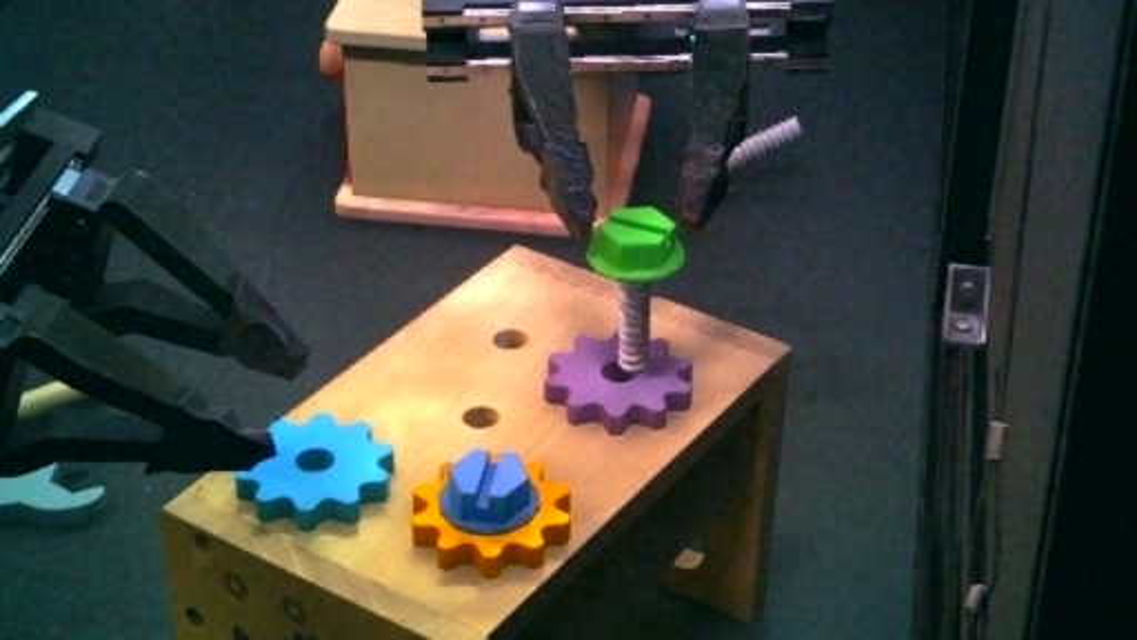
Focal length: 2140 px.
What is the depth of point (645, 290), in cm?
74.3
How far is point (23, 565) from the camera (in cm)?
88.2
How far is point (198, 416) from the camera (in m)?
0.618
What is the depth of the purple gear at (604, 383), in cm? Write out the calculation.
Real span ≈ 5.2 cm
Edge pixels: (544, 383), (690, 383)
Apparent span = 690 − 544 = 146 px
Depth = focal length × real span ÷ apparent span = 2140 × 5.2 ÷ 146 = 76.2 cm
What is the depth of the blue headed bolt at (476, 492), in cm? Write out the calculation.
Real span ≈ 3.3 cm
Edge pixels: (439, 492), (539, 492)
Apparent span = 539 − 439 = 100 px
Depth = focal length × real span ÷ apparent span = 2140 × 3.3 ÷ 100 = 70.6 cm
